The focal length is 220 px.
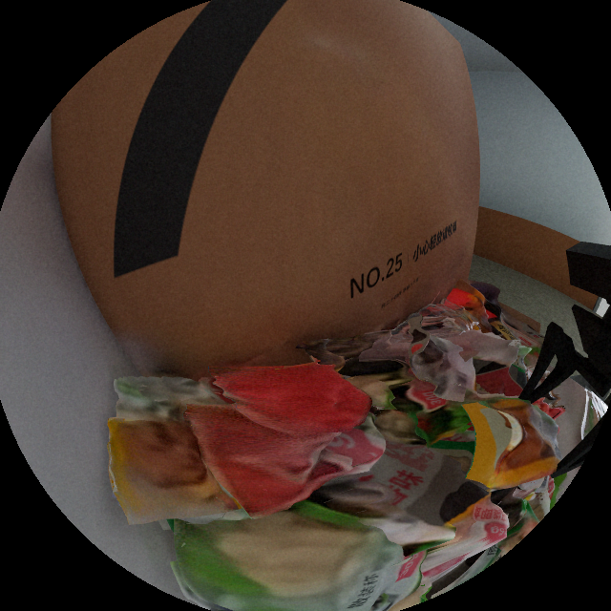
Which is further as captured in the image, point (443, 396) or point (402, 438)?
point (443, 396)

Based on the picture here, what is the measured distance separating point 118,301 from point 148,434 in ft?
0.401

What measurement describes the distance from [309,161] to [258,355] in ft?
0.610

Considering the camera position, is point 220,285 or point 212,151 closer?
point 212,151

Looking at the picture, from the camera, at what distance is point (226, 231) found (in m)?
0.151

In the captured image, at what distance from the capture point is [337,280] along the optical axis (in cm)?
21.4

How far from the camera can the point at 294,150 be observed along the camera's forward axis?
5.47 inches

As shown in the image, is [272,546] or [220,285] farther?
[220,285]

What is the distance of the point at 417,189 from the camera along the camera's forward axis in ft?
0.743

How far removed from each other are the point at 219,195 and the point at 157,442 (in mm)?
178

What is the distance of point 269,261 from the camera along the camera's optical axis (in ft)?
0.575

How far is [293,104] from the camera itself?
0.389ft

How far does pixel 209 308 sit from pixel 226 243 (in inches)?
2.30

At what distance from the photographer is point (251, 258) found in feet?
0.552

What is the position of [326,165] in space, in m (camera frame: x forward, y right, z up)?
(0.156, 0.018, 0.115)

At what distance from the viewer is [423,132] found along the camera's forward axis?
0.637 feet

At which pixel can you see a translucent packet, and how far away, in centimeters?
(430, 354), 19.6 centimeters

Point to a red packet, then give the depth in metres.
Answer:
[279, 394], 0.152 metres

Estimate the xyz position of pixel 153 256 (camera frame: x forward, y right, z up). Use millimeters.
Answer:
(141, -119, 39)
